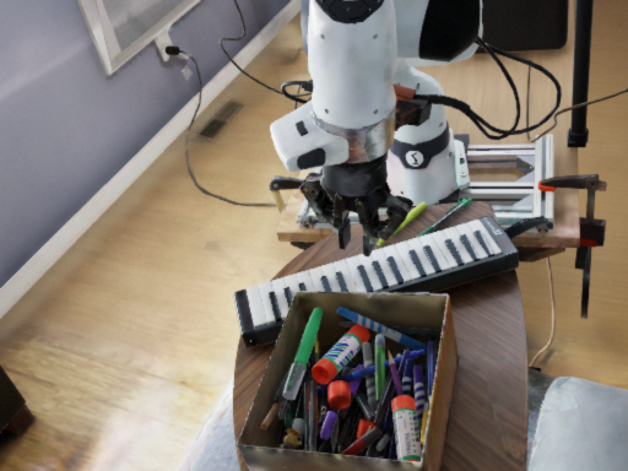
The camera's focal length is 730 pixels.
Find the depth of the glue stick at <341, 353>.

878 mm

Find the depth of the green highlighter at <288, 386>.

850 mm

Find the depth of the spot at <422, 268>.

1020 mm

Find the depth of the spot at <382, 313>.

927 mm

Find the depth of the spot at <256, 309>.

1023 mm

